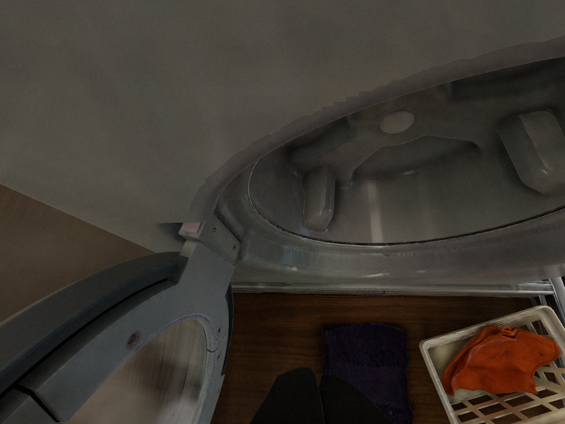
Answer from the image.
Query: In this picture, how far from the camera is the white plastic basket seen at (439, 359)?
A. 0.469m
B. 0.316m
Result: B. 0.316m
Query: In this picture, how far from the camera is the orange cloth seen at (481, 360)?
A. 0.470m
B. 0.753m
C. 0.293m
D. 1.205m
Result: C. 0.293m
Query: In this picture, how far from the camera is pixel (34, 131)?
A. 0.072m
B. 0.018m
C. 0.036m
Result: A. 0.072m
Query: In this picture, how far from the camera is pixel (328, 350)?
A. 0.322m
B. 0.608m
Result: A. 0.322m
